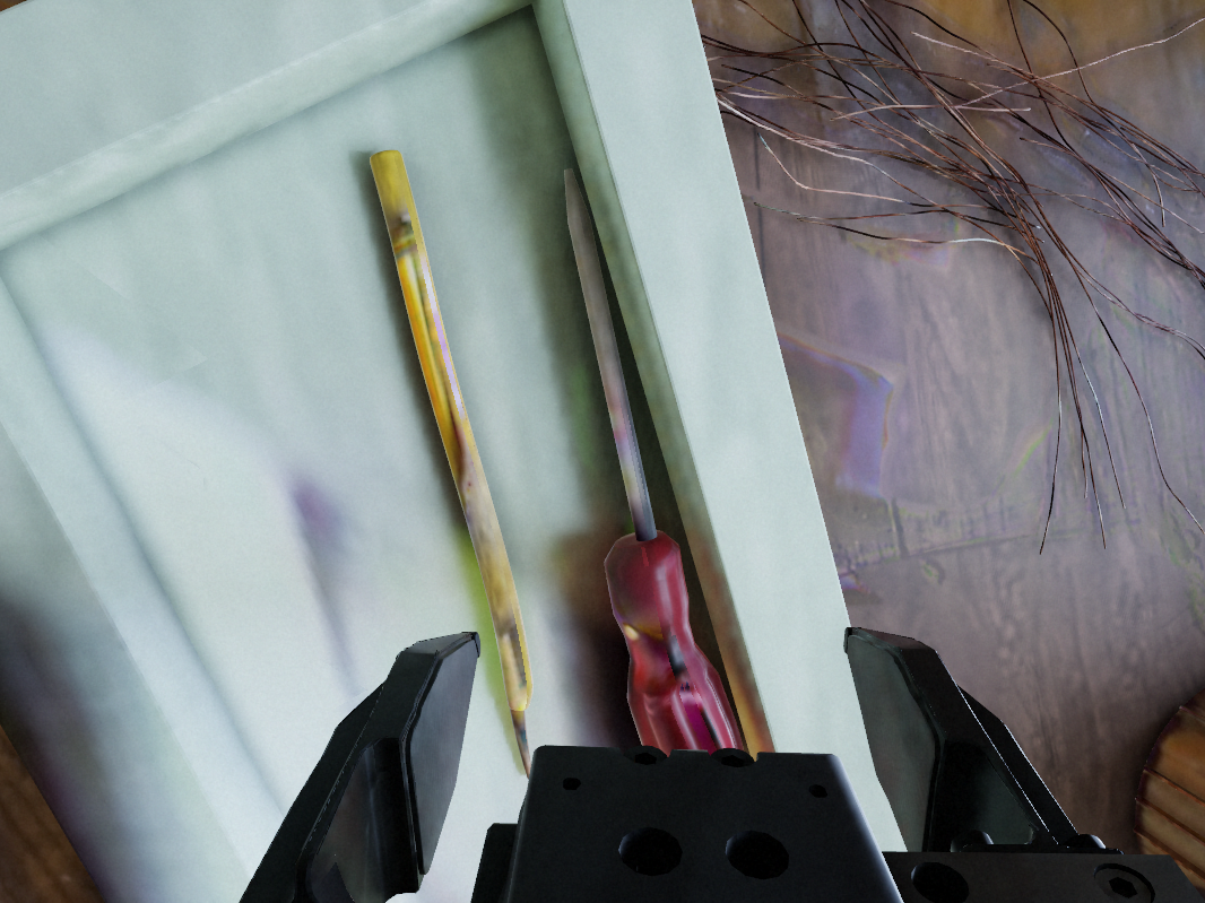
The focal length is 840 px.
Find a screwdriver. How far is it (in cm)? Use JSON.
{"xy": [674, 682], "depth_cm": 21.5}
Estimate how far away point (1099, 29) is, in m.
0.293
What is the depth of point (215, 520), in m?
0.207
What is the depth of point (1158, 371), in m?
0.318
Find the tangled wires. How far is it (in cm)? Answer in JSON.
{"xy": [1181, 170], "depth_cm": 29.9}
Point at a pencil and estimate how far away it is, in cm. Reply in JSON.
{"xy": [398, 180], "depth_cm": 19.8}
